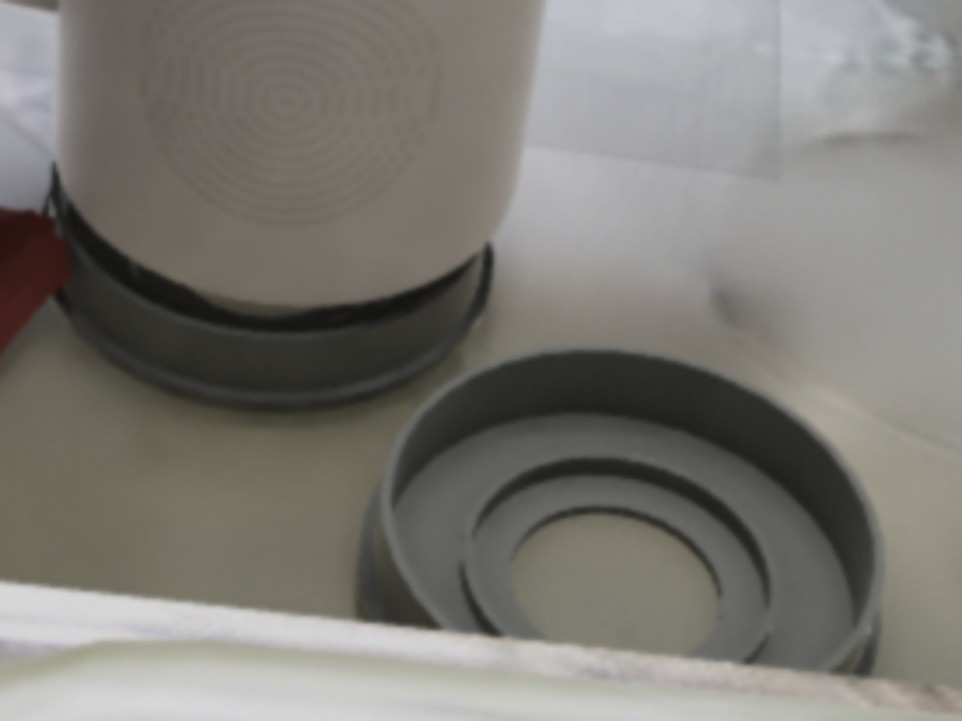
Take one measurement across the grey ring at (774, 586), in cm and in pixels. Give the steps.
True span ≈ 12.4 cm
Opposite edges: (385, 472), (877, 526)
Apparent span = √((877 - 385)² + (526 - 472)²) = 495 px
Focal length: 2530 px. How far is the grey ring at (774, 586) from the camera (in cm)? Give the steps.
Depth = focal length × true span / apparent span = 2530 × 12.4 / 495 = 63.4 cm
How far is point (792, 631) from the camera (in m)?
0.64
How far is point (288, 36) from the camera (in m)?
0.61
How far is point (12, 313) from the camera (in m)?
0.69
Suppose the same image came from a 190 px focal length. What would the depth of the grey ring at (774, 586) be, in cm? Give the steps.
Depth = focal length × true span / apparent span = 190 × 12.4 / 495 = 4.8 cm
